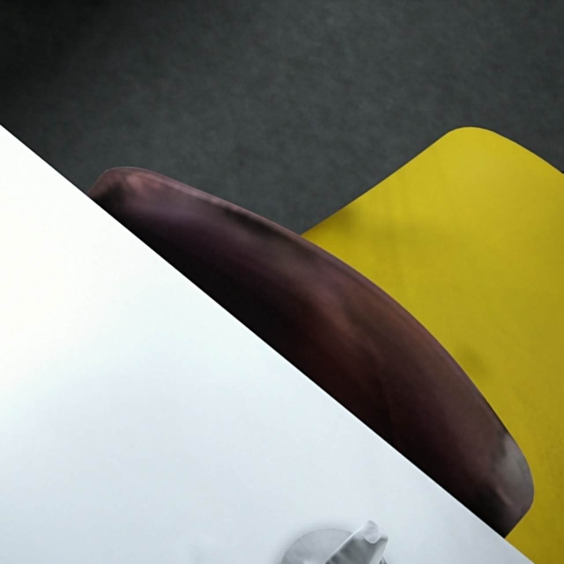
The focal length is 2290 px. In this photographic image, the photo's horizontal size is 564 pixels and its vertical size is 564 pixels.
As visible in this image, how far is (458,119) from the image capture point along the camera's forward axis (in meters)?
3.07

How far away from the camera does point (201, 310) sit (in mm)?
1931

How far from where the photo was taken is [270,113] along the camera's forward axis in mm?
2986

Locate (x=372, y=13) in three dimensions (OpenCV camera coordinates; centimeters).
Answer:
(12.3, -36.6, 312.0)

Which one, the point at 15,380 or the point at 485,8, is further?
the point at 485,8

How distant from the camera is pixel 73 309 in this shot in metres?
1.90

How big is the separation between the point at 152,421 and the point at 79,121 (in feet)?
3.56

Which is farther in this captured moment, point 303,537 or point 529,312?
point 529,312

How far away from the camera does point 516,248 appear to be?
236.4cm

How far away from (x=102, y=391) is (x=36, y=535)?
14.2cm

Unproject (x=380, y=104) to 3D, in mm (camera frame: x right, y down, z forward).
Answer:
(130, -236, 3046)

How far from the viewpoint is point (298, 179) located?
9.665ft

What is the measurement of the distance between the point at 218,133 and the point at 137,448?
3.757 feet

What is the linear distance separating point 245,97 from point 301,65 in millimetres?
101

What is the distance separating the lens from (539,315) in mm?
2341

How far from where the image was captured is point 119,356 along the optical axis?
74.27 inches

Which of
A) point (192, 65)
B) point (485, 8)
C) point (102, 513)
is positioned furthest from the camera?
point (485, 8)

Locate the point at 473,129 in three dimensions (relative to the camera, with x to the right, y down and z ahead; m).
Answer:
(0.203, -0.161, 2.423)

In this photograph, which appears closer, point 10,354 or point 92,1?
point 10,354

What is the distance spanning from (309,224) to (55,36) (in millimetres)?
409

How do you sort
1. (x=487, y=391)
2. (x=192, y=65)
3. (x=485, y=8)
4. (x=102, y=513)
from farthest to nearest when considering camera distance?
(x=485, y=8) → (x=192, y=65) → (x=487, y=391) → (x=102, y=513)

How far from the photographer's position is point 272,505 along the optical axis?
1859mm

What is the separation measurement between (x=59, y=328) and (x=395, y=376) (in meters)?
0.29
